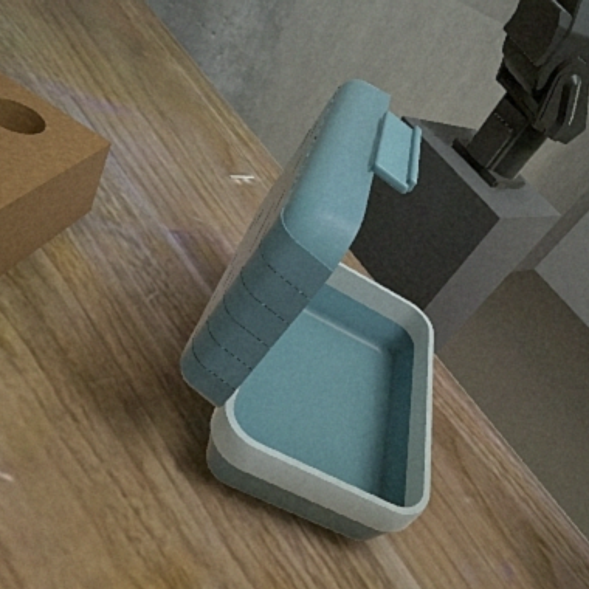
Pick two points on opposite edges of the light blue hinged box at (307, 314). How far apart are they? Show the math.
Actual span ≈ 12.4 cm
Endpoints: (303, 517), (312, 125)
Span in the image = √((312 - 303)² + (517 - 125)²) = 392 px
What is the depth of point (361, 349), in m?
0.287
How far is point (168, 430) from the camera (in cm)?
20.5
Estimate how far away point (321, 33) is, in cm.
103.9
